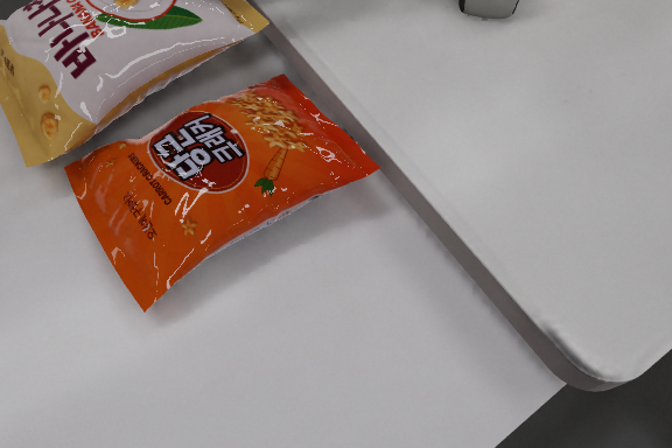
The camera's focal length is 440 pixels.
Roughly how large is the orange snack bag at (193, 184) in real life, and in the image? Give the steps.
True size ≈ 21.7 cm
Opposite edges: (99, 242), (318, 109)
Apparent size = √((318 − 99)² + (242 − 109)²) = 256 px
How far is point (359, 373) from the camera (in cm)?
32.7
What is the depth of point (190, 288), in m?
0.347
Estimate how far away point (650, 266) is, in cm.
34.6
